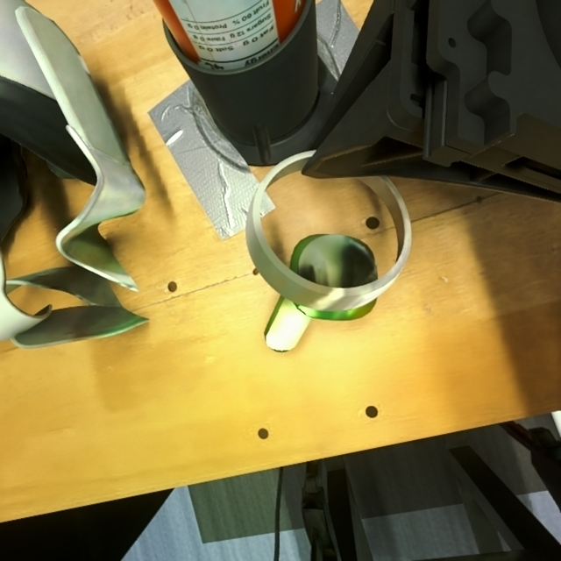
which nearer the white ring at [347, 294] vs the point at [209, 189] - the white ring at [347, 294]
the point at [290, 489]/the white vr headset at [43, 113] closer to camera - the white vr headset at [43, 113]
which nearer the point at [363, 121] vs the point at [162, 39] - the point at [363, 121]
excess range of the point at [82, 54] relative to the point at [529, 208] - 0.055m
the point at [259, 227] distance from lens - 0.122m
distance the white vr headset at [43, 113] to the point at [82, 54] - 0.128m
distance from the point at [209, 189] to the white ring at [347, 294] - 0.143m
